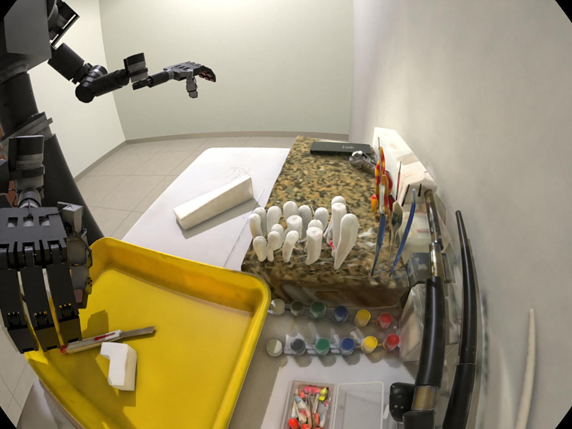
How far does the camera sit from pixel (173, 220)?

18.6 in

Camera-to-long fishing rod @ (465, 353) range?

6.3 in

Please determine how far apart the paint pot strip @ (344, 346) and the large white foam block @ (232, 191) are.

14.1 in

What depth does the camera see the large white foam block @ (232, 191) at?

18.8 in

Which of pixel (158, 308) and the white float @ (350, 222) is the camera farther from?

pixel (158, 308)

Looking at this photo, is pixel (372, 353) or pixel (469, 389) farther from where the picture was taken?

pixel (372, 353)

